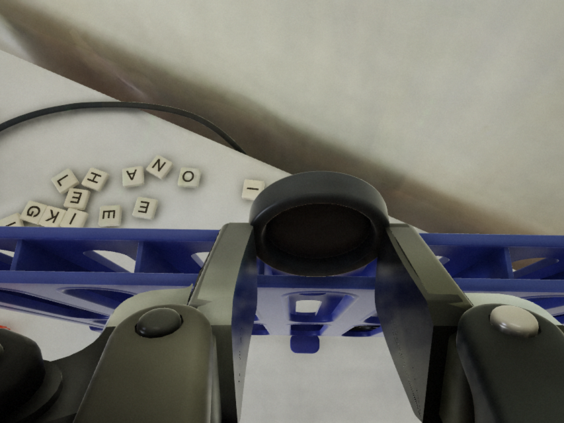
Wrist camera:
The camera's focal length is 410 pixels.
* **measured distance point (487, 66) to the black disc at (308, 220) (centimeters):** 22.4
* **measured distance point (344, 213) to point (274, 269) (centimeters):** 6.8
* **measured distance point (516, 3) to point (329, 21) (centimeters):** 12.0
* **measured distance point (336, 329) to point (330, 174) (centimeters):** 17.6
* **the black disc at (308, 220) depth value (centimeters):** 9.0
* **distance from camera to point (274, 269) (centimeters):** 15.0
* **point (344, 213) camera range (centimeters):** 8.8
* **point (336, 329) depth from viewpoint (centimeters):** 24.0
